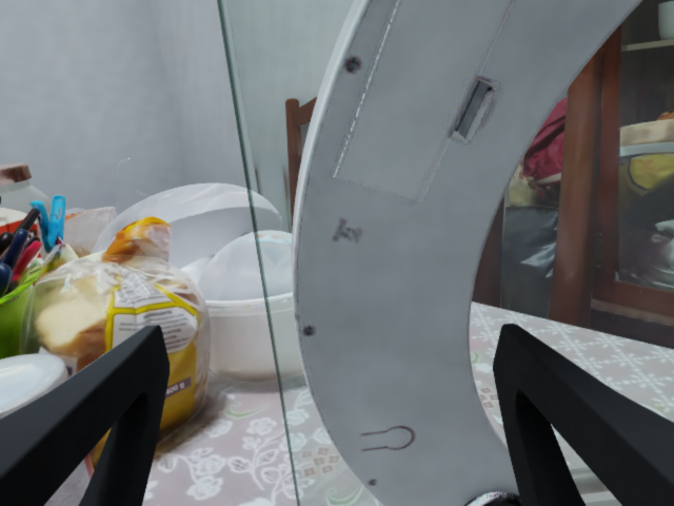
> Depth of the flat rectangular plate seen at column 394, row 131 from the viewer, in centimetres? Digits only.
12
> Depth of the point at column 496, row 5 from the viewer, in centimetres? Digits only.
11
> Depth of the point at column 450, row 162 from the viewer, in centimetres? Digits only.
12
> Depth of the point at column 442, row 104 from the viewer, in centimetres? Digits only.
12
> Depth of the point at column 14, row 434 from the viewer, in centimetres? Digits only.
7
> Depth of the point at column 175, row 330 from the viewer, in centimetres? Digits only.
37
